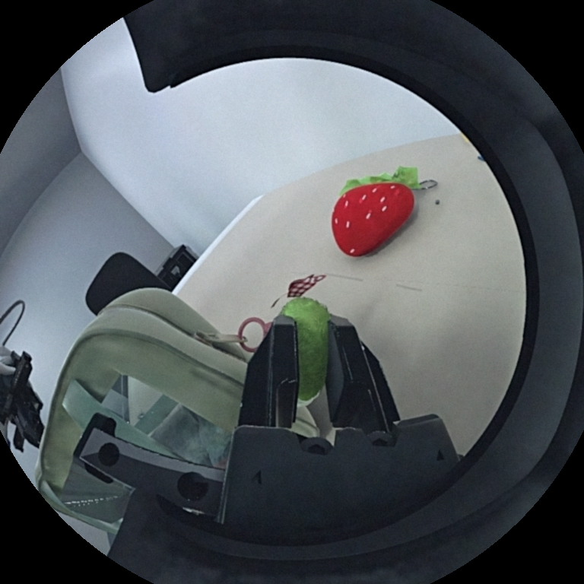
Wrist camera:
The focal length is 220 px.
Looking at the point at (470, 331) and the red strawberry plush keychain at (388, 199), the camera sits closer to the point at (470, 331).
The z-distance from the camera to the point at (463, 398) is 9 centimetres.
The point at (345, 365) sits 6 centimetres from the camera.
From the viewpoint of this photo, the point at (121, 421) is 6 centimetres away.
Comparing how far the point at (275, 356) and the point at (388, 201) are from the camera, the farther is the point at (388, 201).
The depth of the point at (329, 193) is 40 centimetres.
